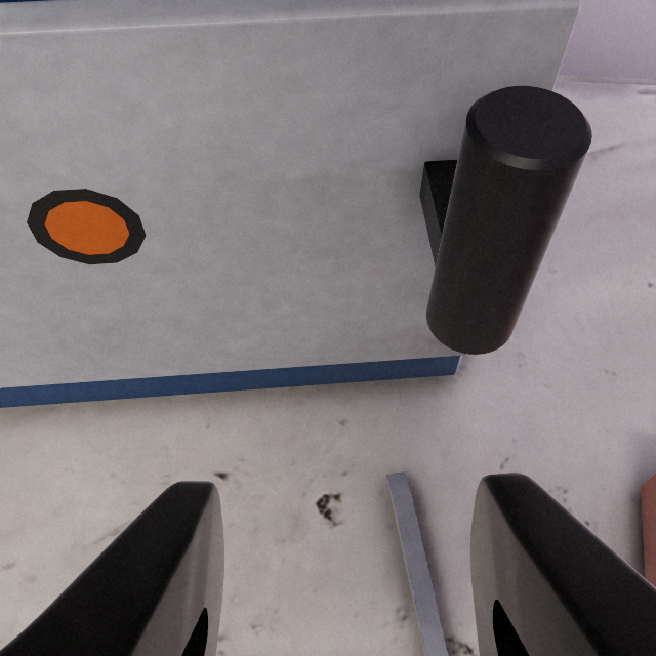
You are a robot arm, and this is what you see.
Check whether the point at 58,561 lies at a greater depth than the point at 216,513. Yes
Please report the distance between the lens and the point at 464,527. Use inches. About 8.3 in from the camera.
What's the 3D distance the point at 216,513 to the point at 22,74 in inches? roughly 3.3 in
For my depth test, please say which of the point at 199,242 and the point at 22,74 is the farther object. The point at 199,242 is more distant.
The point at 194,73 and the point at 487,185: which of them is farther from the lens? I'd go with the point at 194,73.
